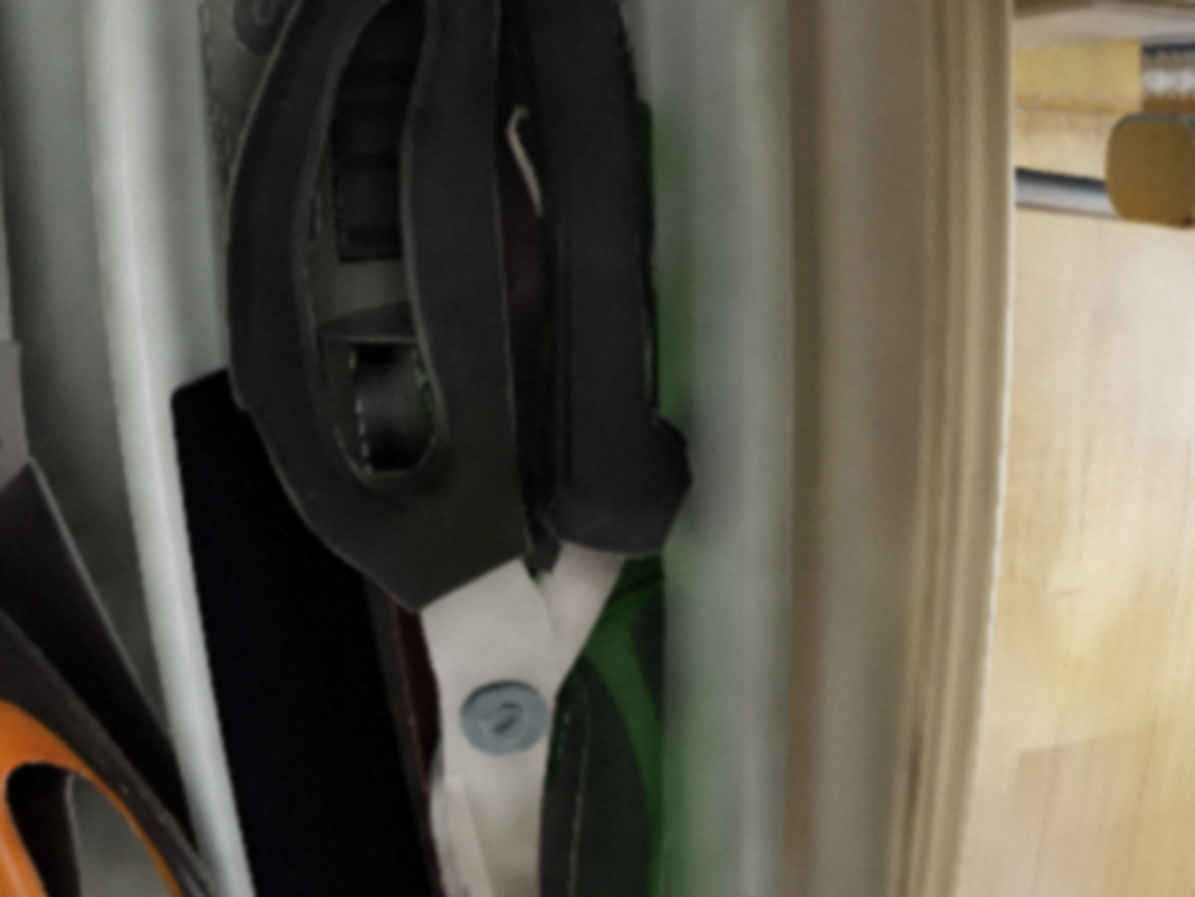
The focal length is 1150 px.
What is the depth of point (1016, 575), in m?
1.11
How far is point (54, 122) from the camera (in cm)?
18.4
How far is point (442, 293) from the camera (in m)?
0.17
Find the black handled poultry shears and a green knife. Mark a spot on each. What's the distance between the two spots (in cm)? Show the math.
Black handled poultry shears: pixel (554, 125), depth ≈ 16.7 cm
Green knife: pixel (613, 675), depth ≈ 22.0 cm
Gap across the image ≈ 9.2 cm
Depth gap = 22.0 − 16.7 = 5.3 cm
Distance = √(gap across the image² + depth gap²) = √(9.2² + 5.3²) = 10.6 cm
